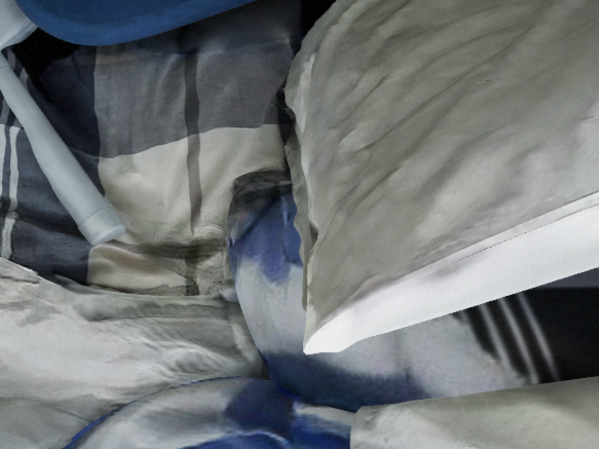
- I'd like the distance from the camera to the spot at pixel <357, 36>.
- 69 centimeters
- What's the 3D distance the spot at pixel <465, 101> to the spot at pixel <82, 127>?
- 39 centimeters
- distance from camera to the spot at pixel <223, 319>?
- 79 centimeters
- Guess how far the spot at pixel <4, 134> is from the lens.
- 82 centimeters
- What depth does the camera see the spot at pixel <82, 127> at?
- 86 centimeters
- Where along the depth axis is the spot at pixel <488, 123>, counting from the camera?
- 54 centimeters
